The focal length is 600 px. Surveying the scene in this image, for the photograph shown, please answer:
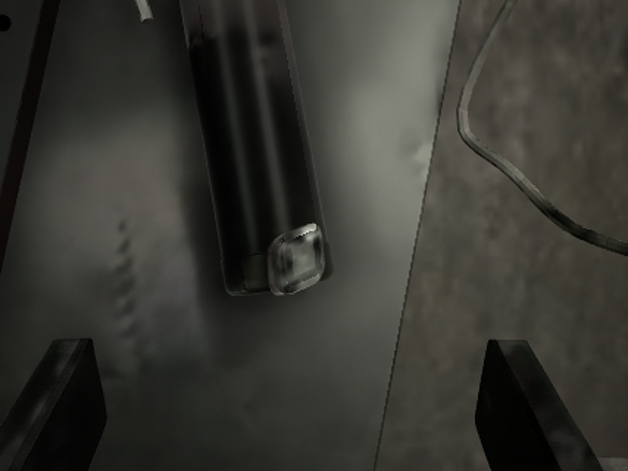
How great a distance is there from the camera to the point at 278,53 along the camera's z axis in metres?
0.208

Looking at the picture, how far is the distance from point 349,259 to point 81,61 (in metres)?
0.134

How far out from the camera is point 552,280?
109.7cm

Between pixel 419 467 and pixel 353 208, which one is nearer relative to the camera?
pixel 353 208

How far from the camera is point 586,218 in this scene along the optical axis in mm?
1113

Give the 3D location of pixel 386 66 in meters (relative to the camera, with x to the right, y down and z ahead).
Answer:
(0.030, -0.070, 0.250)

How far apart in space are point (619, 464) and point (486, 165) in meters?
1.054

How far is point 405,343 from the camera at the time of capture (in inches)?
41.58

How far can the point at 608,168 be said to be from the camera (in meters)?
1.124

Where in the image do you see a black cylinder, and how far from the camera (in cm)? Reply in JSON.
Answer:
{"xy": [272, 258], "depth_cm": 19.0}

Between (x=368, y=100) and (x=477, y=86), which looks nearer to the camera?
(x=368, y=100)

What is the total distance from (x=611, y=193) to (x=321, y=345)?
1041mm

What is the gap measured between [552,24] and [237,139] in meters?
1.099

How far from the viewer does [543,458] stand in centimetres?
8.8

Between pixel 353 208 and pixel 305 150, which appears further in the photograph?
pixel 353 208

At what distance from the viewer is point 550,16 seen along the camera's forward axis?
3.705ft

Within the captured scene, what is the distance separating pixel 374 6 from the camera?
25.1 cm

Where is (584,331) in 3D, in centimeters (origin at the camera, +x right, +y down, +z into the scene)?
(48.8, 17.4, 109.8)
